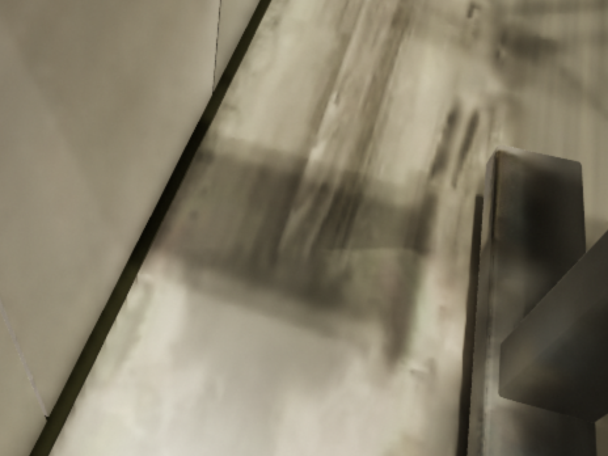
The distance from the camera to the spot at x=530, y=426 comes out to 62.7 cm.
distance from the spot at x=598, y=32 to the spot at x=452, y=181 is roughly 42.3 cm
The distance from the camera to the spot at x=598, y=32 is 113.4 cm.
A string stretched from the spot at x=551, y=418 to the spot at x=277, y=85 would measure 54.8 cm.
Measured from the camera, the closer of the spot at x=303, y=236 and the spot at x=277, y=85 is the spot at x=303, y=236.
The z-distance from the camera to the spot at x=452, y=181 is 90.6 cm.
The distance from the camera to the spot at x=551, y=418 is 63.5 cm.
The distance from the camera to the spot at x=277, y=186 is 85.3 cm.
